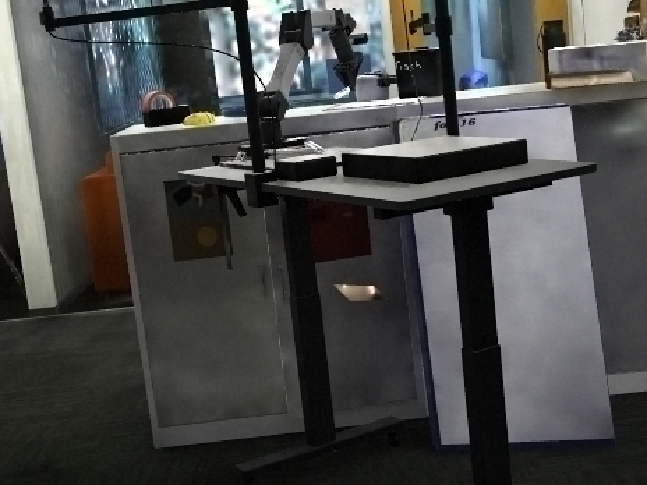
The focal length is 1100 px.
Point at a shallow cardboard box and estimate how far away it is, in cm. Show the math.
Position in the image: (554, 81)
Endpoints: (545, 82), (631, 75)
Span in pixels = √((631 − 545)² + (82 − 75)²) = 86 px
Actual span ≈ 27.2 cm
Distance = focal length × actual span / span in pixels = 1100 × 27.2 / 86 = 347.9 cm
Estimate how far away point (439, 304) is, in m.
3.412
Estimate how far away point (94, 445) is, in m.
3.780
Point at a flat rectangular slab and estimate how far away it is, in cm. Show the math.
Position in the image: (451, 155)
Endpoints: (343, 174), (526, 144)
Span in pixels = √((526 − 343)² + (174 − 144)²) = 185 px
Actual span ≈ 44.9 cm
Distance = focal length × actual span / span in pixels = 1100 × 44.9 / 185 = 267.0 cm
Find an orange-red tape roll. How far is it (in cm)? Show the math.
Position in the image: (173, 113)
Endpoints: (143, 110), (187, 104)
Span in pixels = √((187 − 143)² + (110 − 104)²) = 44 px
Actual span ≈ 15.5 cm
Distance = focal length × actual span / span in pixels = 1100 × 15.5 / 44 = 387.5 cm
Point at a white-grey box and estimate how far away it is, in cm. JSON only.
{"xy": [626, 50], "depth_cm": 349.0}
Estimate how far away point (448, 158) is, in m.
2.468
